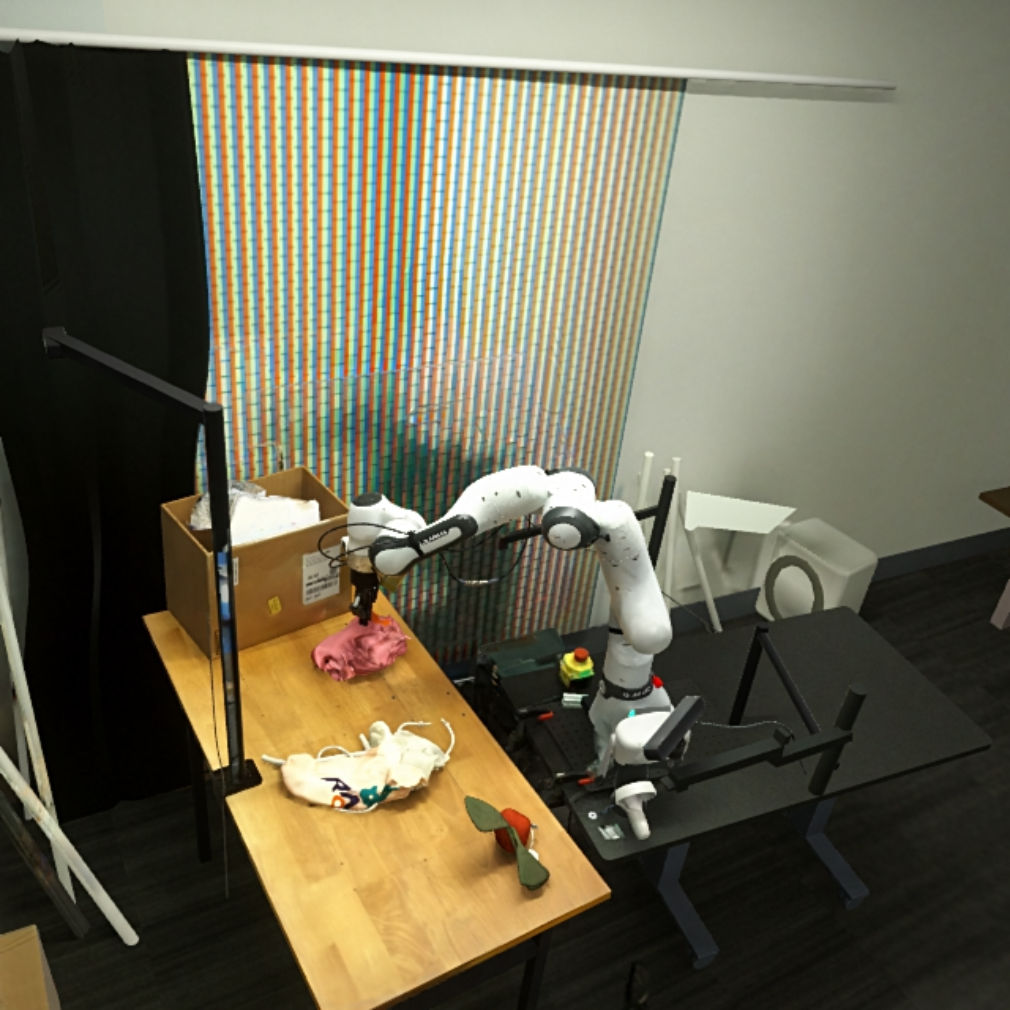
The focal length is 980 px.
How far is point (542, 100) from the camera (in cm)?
260.5
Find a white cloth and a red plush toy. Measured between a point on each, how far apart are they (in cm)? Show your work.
White cloth: pixel (420, 755), depth ≈ 207.5 cm
Red plush toy: pixel (508, 826), depth ≈ 192.9 cm
Gap in the image plane ≈ 21.4 cm
Depth gap = 207.5 − 192.9 = 14.6 cm
Total distance = √(gap in the image plane² + depth gap²) = √(21.4² + 14.6²) = 25.9 cm
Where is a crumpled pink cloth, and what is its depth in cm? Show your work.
Position in the image: (382, 647)
Edge pixels: (328, 673), (397, 623)
Apparent span = √((397 − 328)² + (673 − 623)²) = 85 px
Actual span ≈ 20.7 cm
Distance from the camera = focal length × actual span / apparent span = 980 × 20.7 / 85 = 238.7 cm
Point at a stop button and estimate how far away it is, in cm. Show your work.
Position in the image: (570, 676)
Edge pixels: (576, 650), (576, 690)
Apparent span = 690 − 650 = 40 px
Actual span ≈ 11.0 cm
Distance from the camera = focal length × actual span / apparent span = 980 × 11.0 / 40 = 269.5 cm
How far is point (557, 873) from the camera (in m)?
1.939
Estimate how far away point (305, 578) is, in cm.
240.5
